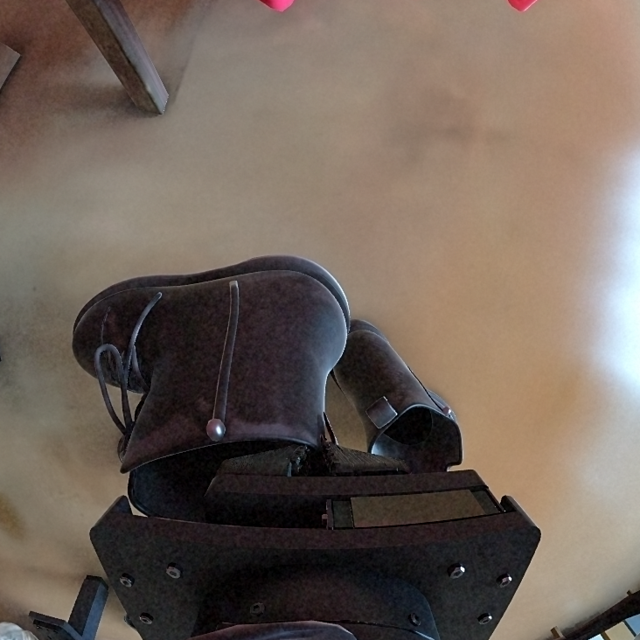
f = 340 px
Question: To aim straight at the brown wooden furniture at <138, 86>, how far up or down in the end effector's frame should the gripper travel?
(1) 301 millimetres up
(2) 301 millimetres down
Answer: 1

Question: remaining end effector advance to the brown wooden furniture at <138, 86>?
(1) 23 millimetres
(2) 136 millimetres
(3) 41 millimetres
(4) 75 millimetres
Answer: 2

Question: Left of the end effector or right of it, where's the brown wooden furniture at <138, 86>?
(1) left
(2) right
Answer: 1

